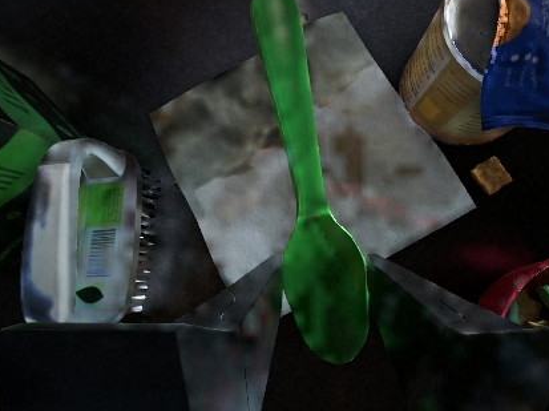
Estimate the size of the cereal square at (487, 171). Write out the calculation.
True span ~ 2.0 cm
Endpoints: (481, 162), (499, 188)
Span in the image = sqrt((499 - 481)**2 + (188 - 162)**2) = 32 px
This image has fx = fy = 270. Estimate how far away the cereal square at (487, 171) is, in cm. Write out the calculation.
Distance from the camera = focal length * true span / span in the image = 270 * 2.0 / 32 = 16.9 cm
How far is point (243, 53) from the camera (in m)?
0.207
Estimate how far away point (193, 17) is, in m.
0.216
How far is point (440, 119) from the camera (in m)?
0.166
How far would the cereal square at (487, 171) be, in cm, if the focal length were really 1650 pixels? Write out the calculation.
Distance from the camera = focal length * true span / span in the image = 1650 * 2.0 / 32 = 103.1 cm
